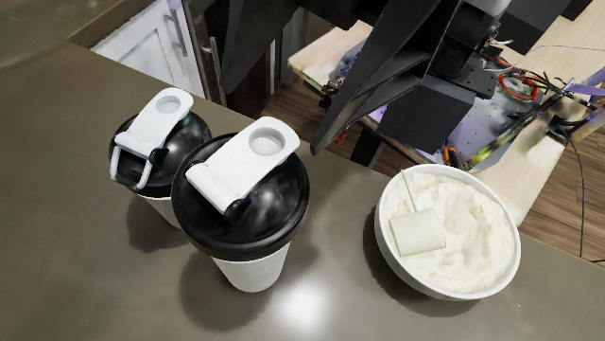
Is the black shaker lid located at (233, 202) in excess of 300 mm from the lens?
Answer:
no
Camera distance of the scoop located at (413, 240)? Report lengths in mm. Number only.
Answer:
336
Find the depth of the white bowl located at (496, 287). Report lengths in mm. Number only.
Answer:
328
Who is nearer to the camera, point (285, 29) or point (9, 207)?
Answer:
point (9, 207)
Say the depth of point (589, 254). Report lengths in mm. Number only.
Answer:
1463
